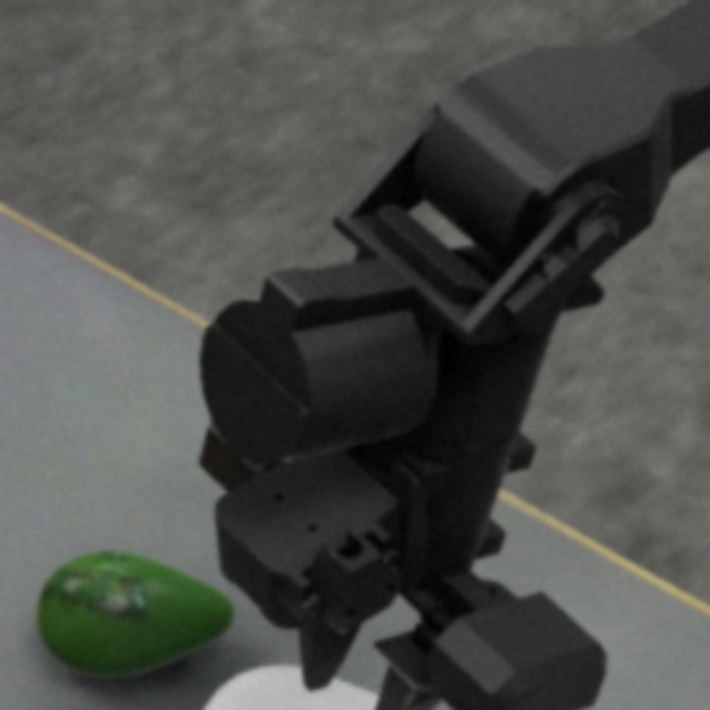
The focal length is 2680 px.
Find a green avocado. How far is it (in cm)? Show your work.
Position in the image: (80, 624)
Opposite edges: (36, 613), (232, 613)
Apparent span = 232 - 36 = 196 px
True span: about 9.1 cm
Depth = focal length * true span / apparent span = 2680 * 9.1 / 196 = 124.4 cm
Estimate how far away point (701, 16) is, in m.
0.97
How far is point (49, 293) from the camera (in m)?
1.46
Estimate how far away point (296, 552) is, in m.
0.96
